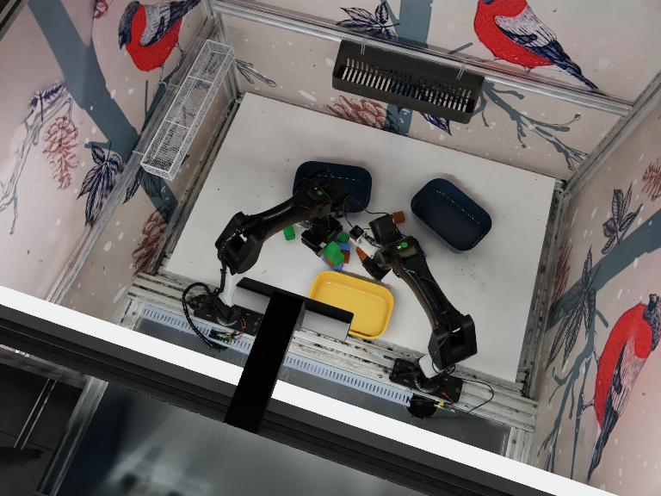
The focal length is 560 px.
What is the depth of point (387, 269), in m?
1.471
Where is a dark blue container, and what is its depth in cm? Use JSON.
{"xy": [448, 201], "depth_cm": 181.6}
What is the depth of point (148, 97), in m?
1.475
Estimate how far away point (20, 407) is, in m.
2.323
